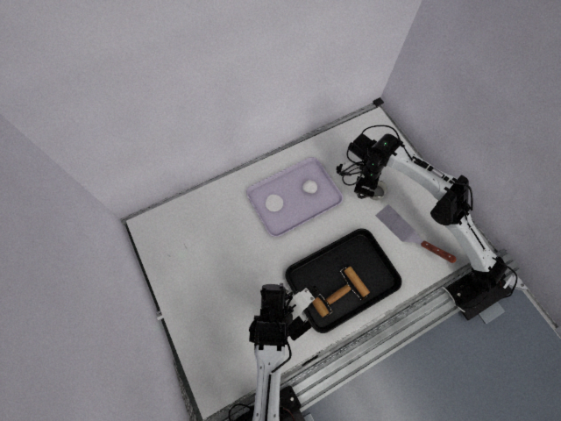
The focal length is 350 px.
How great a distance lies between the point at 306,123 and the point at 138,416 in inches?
42.15

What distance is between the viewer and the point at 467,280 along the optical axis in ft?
3.86

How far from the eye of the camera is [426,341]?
1.14 m

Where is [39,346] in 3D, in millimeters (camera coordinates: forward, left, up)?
(502, 344, -194)

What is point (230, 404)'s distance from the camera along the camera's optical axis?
1067 mm

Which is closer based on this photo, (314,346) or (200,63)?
(200,63)

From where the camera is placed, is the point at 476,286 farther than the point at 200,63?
Yes

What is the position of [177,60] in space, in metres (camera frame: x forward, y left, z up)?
(0.819, 0.241, 0.351)

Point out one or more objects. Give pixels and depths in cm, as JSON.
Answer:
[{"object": "purple tray", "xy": [309, 169], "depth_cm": 134.7}, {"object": "metal scraper", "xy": [396, 221], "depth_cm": 127.6}, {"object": "wooden double ended rolling pin", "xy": [353, 277], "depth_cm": 116.6}]

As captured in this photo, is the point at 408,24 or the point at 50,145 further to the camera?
the point at 408,24

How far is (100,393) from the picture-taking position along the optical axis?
24.05 inches

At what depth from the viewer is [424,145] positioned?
1.39 m

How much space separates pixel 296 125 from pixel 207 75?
1.659 ft

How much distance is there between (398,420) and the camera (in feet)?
3.47

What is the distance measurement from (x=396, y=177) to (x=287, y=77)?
0.58m

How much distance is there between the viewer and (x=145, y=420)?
2.451 feet

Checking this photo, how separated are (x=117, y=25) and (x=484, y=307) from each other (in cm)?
128.6

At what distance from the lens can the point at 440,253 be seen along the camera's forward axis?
3.780 ft
